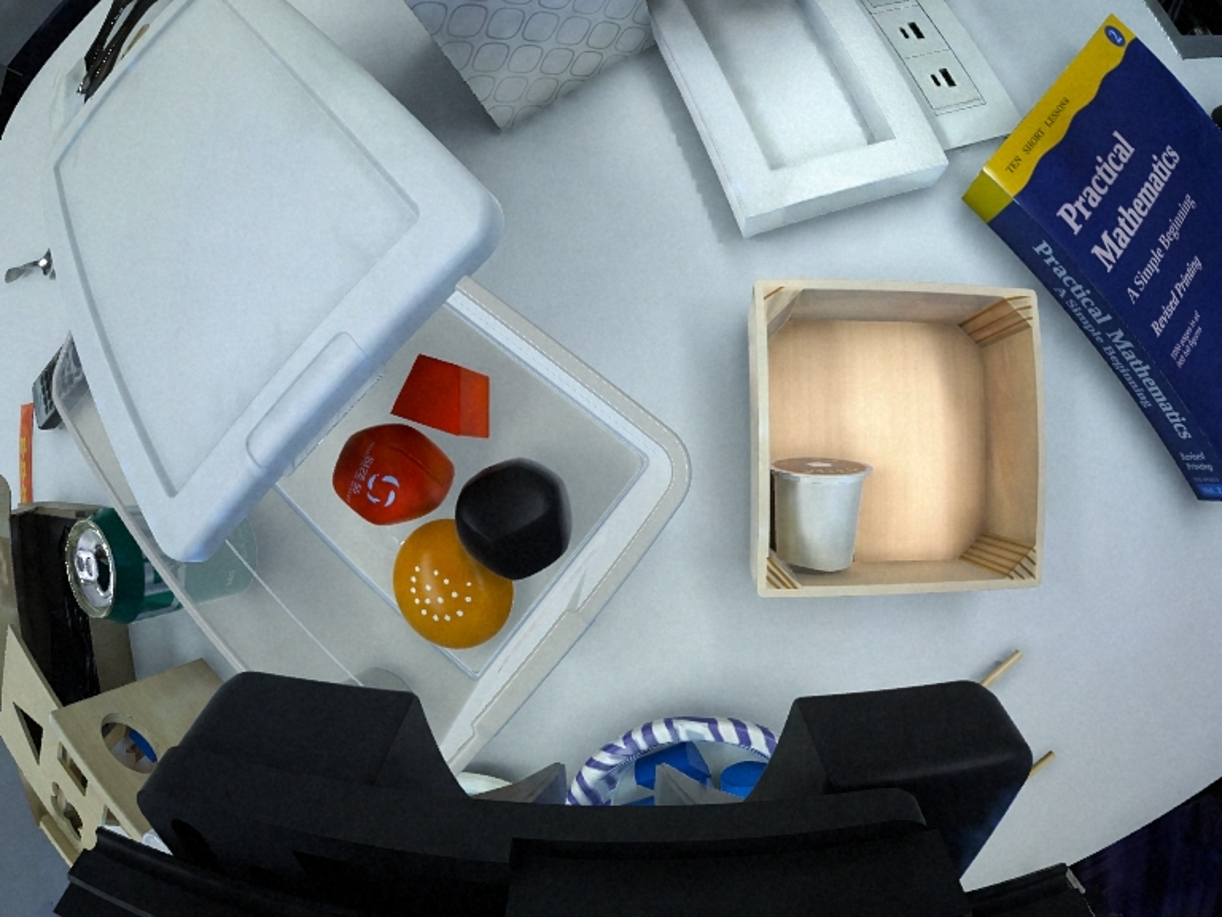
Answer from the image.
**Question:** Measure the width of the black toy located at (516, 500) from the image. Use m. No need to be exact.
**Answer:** My estimate is 0.06 m.

